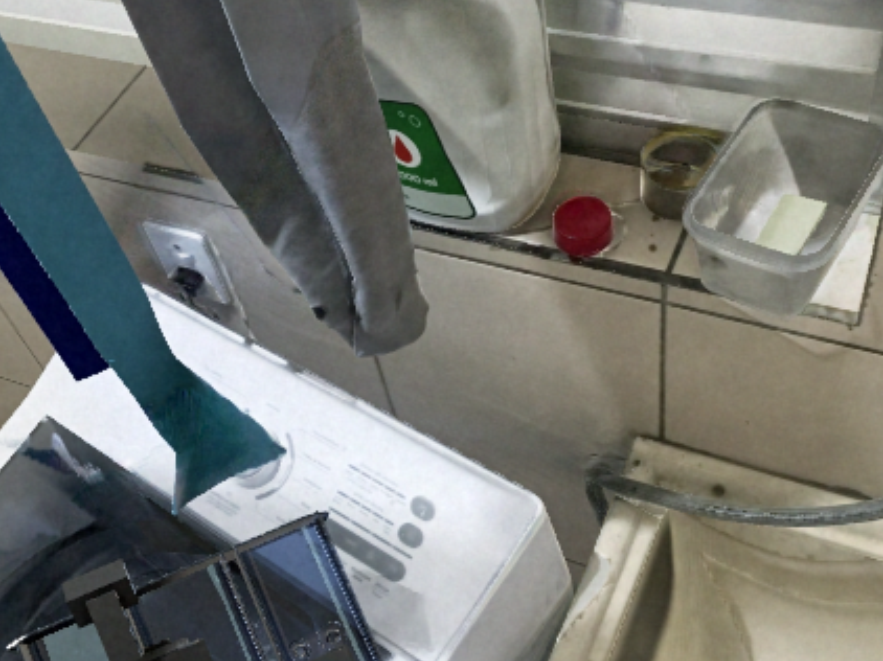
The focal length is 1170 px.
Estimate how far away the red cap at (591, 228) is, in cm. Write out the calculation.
Actual span ≈ 4.9 cm
Edges: (552, 228), (613, 228)
Apparent span = 613 − 552 = 61 px
Depth = focal length × actual span ÷ apparent span = 1170 × 4.9 ÷ 61 = 94.0 cm
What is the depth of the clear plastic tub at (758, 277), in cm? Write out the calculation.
Actual span ≈ 16.4 cm
Edges: (720, 296), (833, 113)
Apparent span = √((833 − 720)² + (296 − 113)²) = 215 px
Depth = focal length × actual span ÷ apparent span = 1170 × 16.4 ÷ 215 = 89.2 cm
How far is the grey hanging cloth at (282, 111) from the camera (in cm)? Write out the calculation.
Actual span ≈ 12.2 cm
Edges: (198, 151), (369, 71)
Apparent span = √((369 − 198)² + (151 − 71)²) = 189 px
Depth = focal length × actual span ÷ apparent span = 1170 × 12.2 ÷ 189 = 75.5 cm
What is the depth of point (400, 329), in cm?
92.5
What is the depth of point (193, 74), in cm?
70.7
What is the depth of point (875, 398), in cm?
94.7
